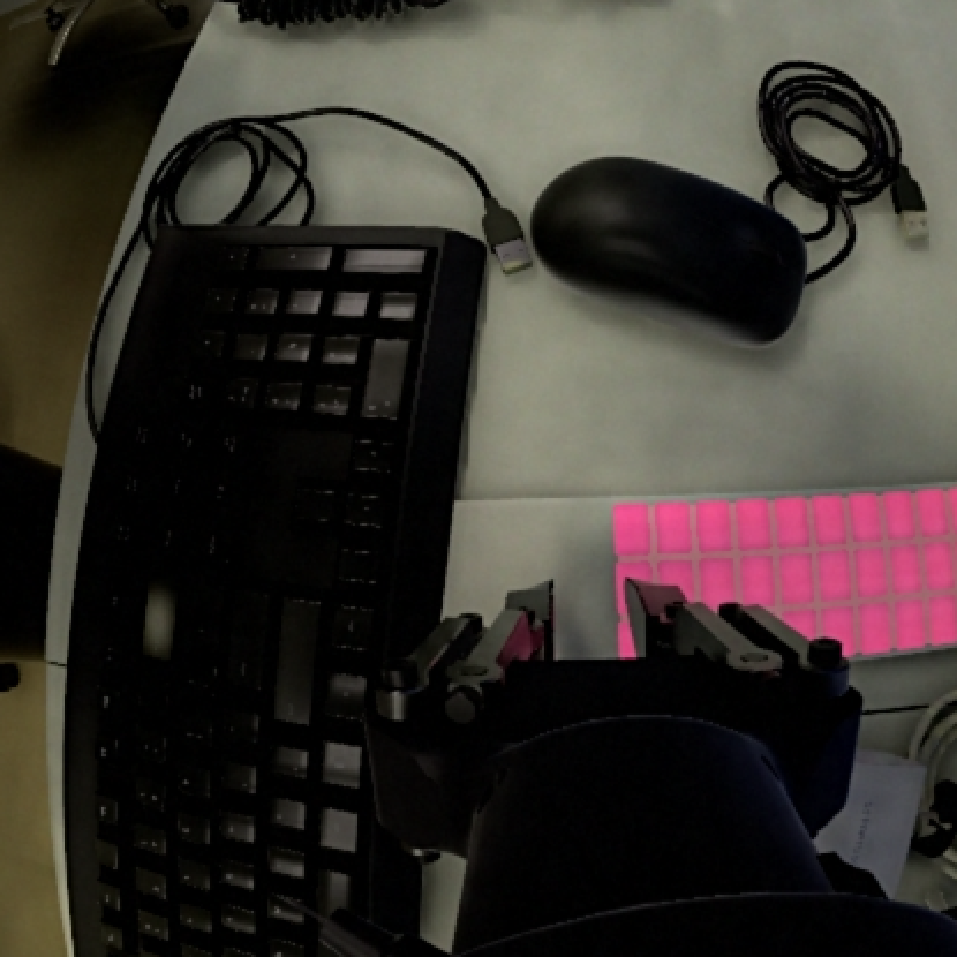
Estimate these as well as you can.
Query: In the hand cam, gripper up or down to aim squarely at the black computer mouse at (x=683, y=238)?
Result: up
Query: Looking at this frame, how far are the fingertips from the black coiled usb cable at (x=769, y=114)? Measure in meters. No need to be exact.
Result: 0.23
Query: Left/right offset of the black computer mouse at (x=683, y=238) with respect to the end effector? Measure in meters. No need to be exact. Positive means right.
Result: 0.04
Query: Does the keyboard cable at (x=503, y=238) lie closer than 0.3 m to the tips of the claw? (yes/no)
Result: yes
